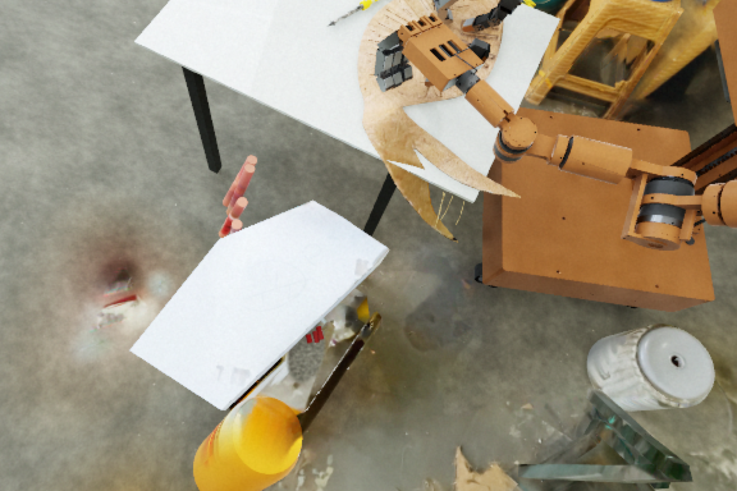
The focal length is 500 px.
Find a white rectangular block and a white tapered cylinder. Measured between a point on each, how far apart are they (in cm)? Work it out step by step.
White rectangular block: at (253, 287), depth ≈ 113.6 cm
White tapered cylinder: at (658, 366), depth ≈ 144.3 cm
Offset across the image ≈ 116.4 cm
Depth offset = 144.3 − 113.6 = 30.7 cm
Distance = √(offset across the image² + depth offset²) = √(116.4² + 30.7²) = 120.4 cm
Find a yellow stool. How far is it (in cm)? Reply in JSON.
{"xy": [626, 14], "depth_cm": 165.8}
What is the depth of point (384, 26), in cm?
127.7
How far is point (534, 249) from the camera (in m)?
1.48
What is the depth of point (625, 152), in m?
0.95
